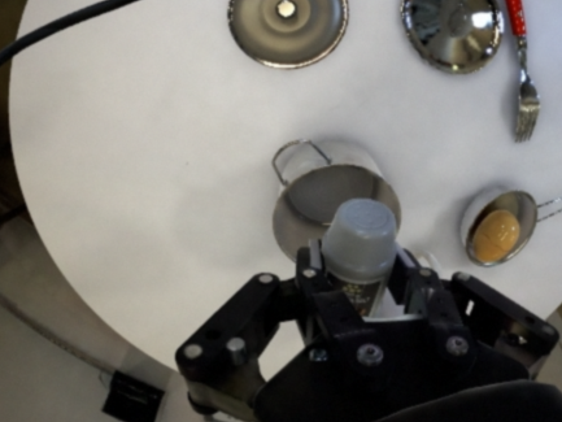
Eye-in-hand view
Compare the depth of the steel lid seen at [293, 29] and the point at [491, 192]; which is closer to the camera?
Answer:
I'd say the steel lid seen at [293, 29].
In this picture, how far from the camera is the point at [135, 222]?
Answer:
Somewhere near 305 mm.
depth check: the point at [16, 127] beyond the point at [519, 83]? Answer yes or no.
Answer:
yes
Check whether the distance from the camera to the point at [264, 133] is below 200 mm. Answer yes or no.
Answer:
no
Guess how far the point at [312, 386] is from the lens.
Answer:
About 66 mm from the camera.
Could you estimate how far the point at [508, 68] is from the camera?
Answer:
Its depth is about 191 mm.
